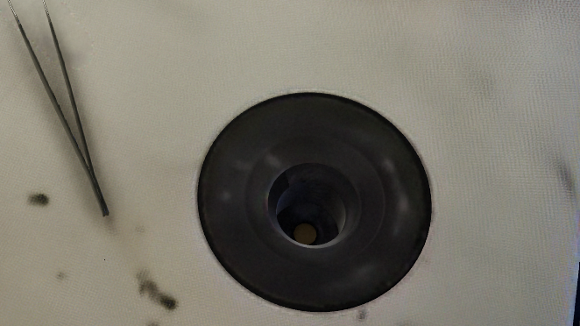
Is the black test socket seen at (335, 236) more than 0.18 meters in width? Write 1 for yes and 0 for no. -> 0
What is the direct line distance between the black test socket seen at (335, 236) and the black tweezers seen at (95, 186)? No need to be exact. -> approximately 0.1 meters
